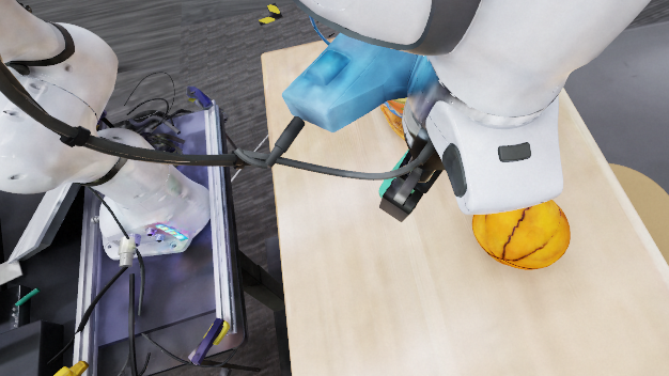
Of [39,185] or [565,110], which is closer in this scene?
[39,185]

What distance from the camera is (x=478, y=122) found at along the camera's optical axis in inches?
8.40

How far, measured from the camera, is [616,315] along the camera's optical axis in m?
0.515

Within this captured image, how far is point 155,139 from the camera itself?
0.965 m

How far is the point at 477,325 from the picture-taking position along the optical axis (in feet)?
1.823

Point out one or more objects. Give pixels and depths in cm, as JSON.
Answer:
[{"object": "mini computer", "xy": [21, 348], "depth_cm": 77.5}]

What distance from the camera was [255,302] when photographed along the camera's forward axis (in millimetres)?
1672

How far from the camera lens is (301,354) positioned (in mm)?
597

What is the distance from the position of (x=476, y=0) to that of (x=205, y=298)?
2.486ft

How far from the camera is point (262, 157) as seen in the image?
0.249 metres

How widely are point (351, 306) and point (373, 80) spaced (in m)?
0.436

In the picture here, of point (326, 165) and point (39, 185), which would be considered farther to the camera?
point (326, 165)

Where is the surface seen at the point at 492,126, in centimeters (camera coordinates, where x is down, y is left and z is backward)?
(-3.5, -9.1, -21.4)

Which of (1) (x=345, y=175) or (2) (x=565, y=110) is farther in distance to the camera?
(2) (x=565, y=110)

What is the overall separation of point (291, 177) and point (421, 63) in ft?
1.803

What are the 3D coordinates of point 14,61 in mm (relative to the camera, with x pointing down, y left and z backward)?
(-151, 373, -548)

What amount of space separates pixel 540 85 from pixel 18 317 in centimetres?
98.9

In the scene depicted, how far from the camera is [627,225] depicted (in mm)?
571
